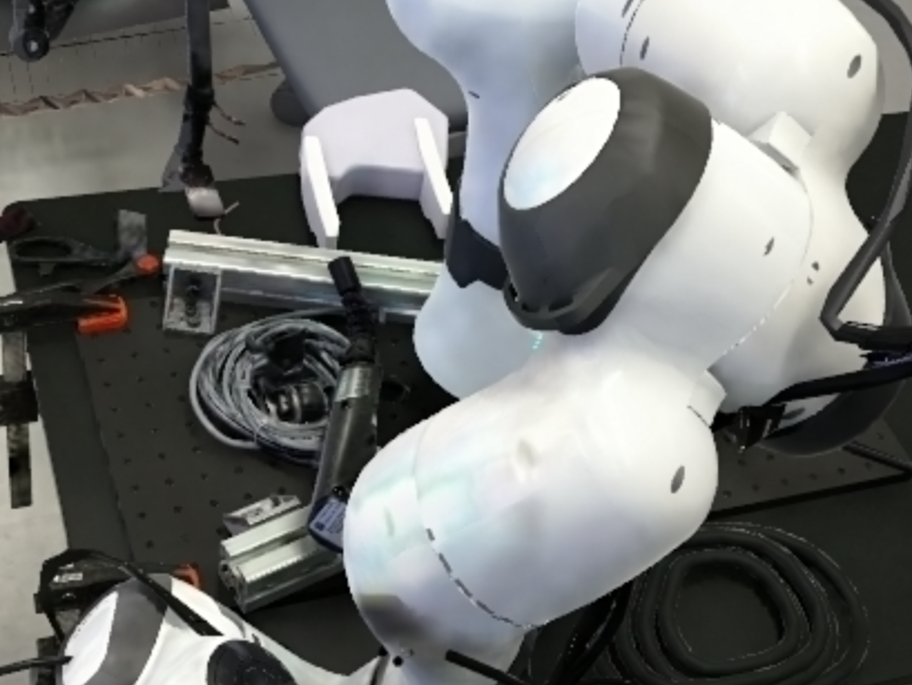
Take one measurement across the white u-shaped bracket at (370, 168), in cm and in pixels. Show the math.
True span ≈ 12.7 cm
Endpoints: (301, 176), (445, 161)
Span in pixels = √((445 − 301)² + (176 − 161)²) = 145 px
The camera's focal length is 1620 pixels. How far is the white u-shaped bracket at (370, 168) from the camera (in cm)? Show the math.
Depth = focal length × true span ÷ span in pixels = 1620 × 12.7 ÷ 145 = 141.9 cm
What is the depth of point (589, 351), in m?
0.69
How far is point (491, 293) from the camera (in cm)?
112.6
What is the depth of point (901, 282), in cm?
146.0
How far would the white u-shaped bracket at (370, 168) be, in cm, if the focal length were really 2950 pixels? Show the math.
Depth = focal length × true span ÷ span in pixels = 2950 × 12.7 ÷ 145 = 258.4 cm
